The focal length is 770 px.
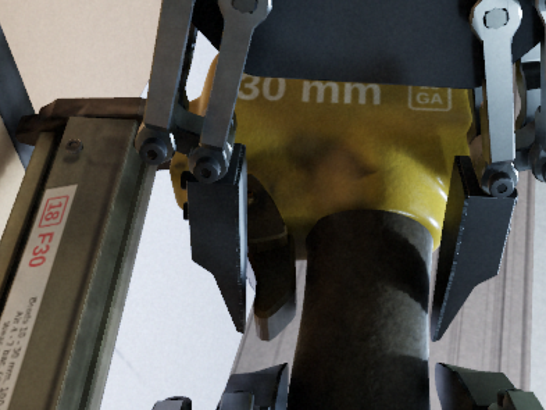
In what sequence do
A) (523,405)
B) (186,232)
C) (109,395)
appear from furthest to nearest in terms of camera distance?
(186,232) → (109,395) → (523,405)

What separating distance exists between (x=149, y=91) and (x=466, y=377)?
0.103 metres

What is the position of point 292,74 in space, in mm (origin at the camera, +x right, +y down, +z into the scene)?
(4, -29, 175)

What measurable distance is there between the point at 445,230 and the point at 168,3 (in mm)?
103

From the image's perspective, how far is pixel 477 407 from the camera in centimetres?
16.7

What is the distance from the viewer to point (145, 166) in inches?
10.43

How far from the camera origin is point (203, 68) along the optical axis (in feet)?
2.682

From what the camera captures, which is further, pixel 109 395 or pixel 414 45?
pixel 109 395

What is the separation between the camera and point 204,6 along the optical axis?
0.167m

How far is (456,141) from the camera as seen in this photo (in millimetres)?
240

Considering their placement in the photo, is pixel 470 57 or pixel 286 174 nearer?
pixel 470 57

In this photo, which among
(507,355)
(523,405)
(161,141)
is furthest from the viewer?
(507,355)

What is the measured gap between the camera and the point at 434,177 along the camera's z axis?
0.790 feet

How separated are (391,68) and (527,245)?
122.4 centimetres

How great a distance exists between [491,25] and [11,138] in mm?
186

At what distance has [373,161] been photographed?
239 millimetres

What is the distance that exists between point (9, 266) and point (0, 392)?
47 millimetres

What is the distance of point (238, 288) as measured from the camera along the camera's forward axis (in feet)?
0.711

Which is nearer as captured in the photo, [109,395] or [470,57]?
[470,57]

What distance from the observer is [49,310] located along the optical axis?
0.222 metres

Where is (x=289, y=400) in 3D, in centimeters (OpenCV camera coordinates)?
(0.5, 5.3, 20.8)

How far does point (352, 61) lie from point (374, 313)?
74 mm

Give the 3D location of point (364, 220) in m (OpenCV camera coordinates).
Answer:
(0.028, 0.005, 0.230)
